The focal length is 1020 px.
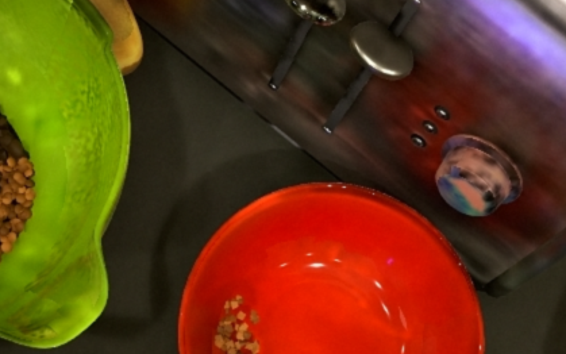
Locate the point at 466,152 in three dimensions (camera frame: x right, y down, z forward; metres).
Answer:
(0.078, -0.011, 0.429)

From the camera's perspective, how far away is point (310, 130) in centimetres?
50.5

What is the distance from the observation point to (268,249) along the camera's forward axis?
49.4 cm

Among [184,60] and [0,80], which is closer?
[0,80]

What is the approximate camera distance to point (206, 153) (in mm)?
532

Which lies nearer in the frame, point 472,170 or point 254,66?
point 472,170

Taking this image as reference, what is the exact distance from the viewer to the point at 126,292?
1.634 feet

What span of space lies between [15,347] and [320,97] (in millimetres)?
185

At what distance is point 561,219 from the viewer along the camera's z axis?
434 mm

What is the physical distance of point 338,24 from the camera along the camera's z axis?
0.435 metres

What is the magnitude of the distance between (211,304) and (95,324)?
59 mm

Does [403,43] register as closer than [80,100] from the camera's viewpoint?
Yes

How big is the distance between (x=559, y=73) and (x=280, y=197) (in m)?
0.145

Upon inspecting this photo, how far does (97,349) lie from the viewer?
1.594ft

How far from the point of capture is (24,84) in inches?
19.62

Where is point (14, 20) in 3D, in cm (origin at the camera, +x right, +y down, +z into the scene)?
(-12.6, -7.3, 48.5)

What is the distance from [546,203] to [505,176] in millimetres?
22
